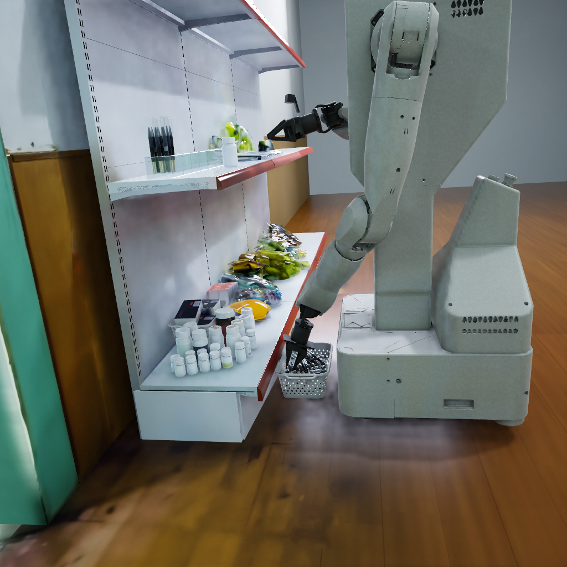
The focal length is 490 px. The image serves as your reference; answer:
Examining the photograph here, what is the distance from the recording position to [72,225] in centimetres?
125.2

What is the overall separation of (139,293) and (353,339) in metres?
0.620

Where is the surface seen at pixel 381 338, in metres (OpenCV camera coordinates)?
(0.276, 0.153, 1.373)

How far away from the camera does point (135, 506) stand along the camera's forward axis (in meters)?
1.165

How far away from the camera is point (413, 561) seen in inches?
37.93

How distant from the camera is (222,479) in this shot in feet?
4.050

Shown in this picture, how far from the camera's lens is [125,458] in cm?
134.6

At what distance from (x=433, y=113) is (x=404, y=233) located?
1.017 feet

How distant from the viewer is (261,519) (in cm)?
109.8

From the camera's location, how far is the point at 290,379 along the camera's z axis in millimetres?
1538

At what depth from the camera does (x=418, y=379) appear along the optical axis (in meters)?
1.276

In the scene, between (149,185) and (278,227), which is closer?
(149,185)

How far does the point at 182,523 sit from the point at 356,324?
72.3 cm

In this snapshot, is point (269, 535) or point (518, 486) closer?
point (269, 535)

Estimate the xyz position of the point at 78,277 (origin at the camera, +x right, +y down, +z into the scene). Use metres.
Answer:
(-0.534, -0.015, 1.273)

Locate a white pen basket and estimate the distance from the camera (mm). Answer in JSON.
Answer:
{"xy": [322, 347], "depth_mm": 1759}

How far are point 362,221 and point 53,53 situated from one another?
86.1 cm
